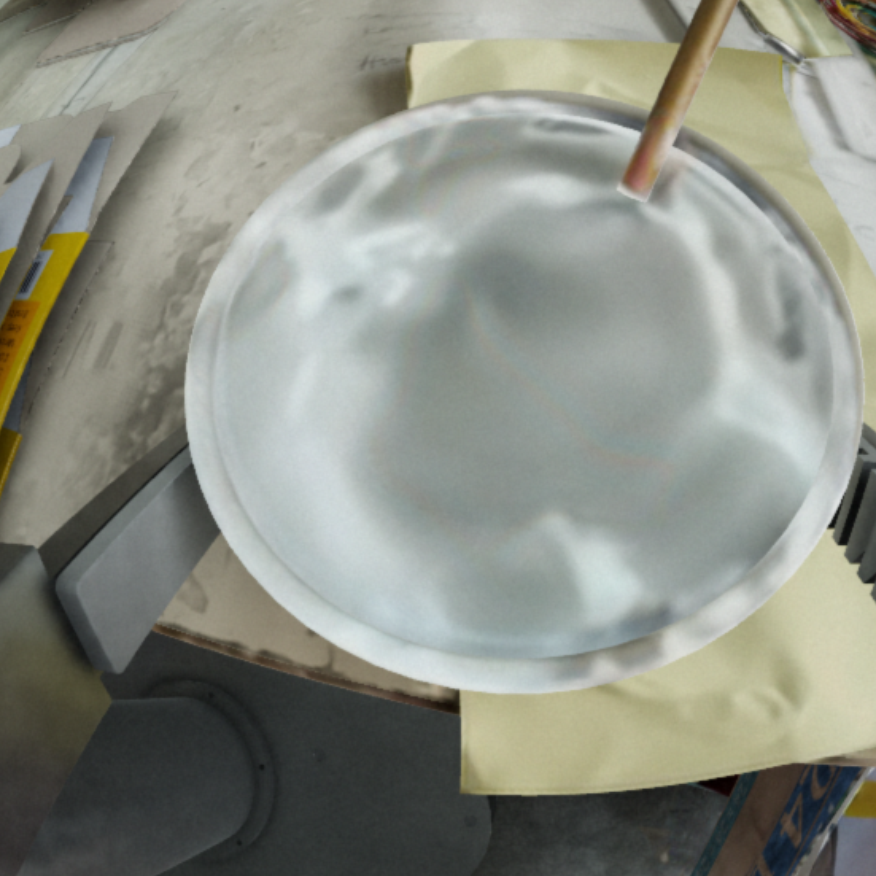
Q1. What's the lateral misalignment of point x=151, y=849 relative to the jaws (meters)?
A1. Left 0.275 m

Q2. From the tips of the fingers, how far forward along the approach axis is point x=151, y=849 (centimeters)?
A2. 7.4 cm

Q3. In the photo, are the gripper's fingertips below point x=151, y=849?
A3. No

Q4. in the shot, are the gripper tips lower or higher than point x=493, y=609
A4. Higher

